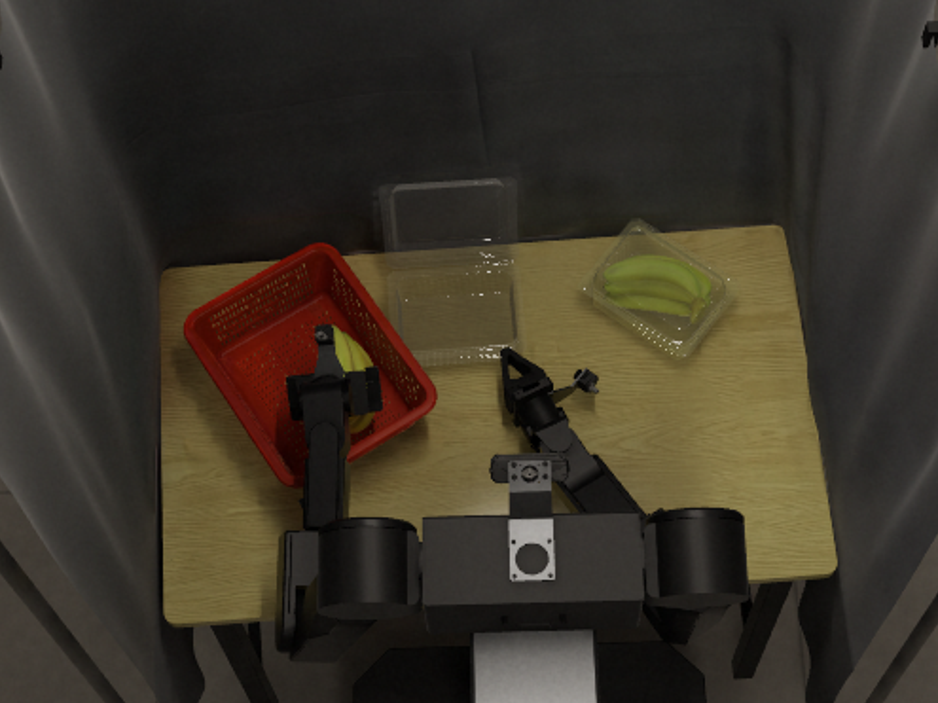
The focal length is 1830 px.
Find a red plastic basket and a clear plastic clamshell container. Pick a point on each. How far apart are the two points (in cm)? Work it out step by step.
Red plastic basket: at (194, 334), depth ≈ 276.6 cm
Clear plastic clamshell container: at (649, 281), depth ≈ 281.5 cm
Offset in the image plane ≈ 69.8 cm
Depth offset = 281.5 - 276.6 = 4.9 cm
Total distance = √(offset in the image plane² + depth offset²) = √(69.8² + 4.9²) = 70.0 cm
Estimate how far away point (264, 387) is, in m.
2.844
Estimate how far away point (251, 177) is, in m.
2.751
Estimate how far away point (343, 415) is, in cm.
258.5
